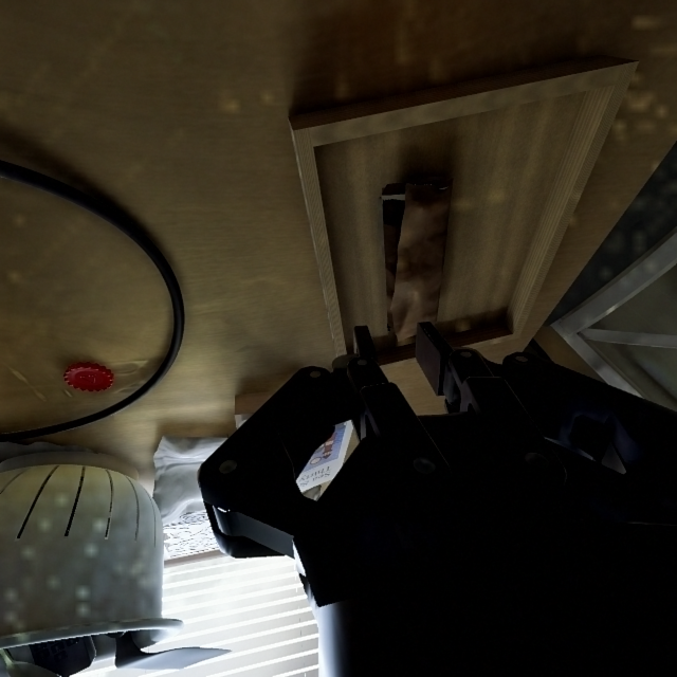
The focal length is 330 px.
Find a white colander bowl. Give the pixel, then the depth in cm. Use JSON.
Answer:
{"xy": [121, 577], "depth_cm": 27.1}

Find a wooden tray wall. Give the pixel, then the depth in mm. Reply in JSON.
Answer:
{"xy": [537, 91], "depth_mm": 157}

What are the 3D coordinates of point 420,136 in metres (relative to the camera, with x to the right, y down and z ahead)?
(0.045, -0.110, 0.177)

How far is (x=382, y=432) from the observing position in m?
0.084

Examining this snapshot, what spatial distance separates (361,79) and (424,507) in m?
0.187

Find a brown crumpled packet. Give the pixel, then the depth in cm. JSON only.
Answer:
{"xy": [412, 244], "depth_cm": 20.5}

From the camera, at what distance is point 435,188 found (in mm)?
185

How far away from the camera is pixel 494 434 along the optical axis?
0.082 metres

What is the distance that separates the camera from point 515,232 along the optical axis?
9.31 inches

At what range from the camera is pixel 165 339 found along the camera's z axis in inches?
9.96

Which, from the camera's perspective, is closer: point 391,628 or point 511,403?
point 391,628

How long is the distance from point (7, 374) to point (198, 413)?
0.145 m

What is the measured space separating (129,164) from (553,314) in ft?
2.726

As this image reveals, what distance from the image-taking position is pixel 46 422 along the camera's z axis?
0.967 feet

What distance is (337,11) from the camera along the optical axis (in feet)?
0.464

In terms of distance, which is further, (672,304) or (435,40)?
(672,304)

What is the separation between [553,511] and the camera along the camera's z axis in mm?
68

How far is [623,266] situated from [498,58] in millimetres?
715

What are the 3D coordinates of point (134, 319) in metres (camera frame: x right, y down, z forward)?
(-0.147, -0.013, 0.235)

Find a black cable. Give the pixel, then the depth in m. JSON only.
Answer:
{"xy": [117, 218], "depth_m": 0.177}

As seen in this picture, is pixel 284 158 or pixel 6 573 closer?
pixel 284 158
